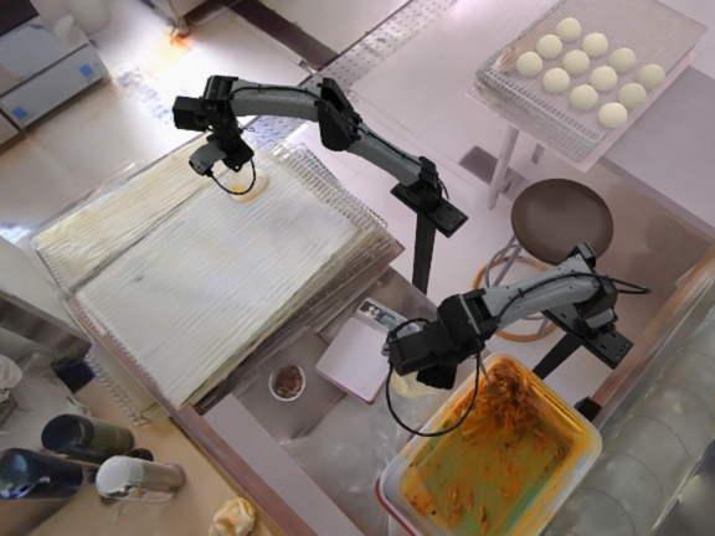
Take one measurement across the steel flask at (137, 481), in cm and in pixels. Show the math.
Real size ≈ 6.9 cm
Edge pixels: (135, 500), (141, 459)
Size in the image = √((141 − 135)² + (500 − 459)²) = 41 px
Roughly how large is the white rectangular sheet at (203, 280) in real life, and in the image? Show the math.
Real size ≈ 55.9 cm
Edge pixels: (125, 353), (306, 188)
Size in the image = √((306 − 125)² + (353 − 188)²) = 245 px
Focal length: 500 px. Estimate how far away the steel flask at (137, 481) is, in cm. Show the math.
Distance = focal length × real size / size in the image = 500 × 6.9 / 41 = 84.1 cm
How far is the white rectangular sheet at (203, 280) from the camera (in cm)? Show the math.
Distance = focal length × real size / size in the image = 500 × 55.9 / 245 = 114.1 cm
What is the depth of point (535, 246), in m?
1.432
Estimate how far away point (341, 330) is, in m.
1.167
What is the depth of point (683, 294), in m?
1.365
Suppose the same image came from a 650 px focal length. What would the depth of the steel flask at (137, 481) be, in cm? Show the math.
Distance = focal length × real size / size in the image = 650 × 6.9 / 41 = 109.4 cm
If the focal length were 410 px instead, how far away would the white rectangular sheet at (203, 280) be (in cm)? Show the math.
Distance = focal length × real size / size in the image = 410 × 55.9 / 245 = 93.5 cm
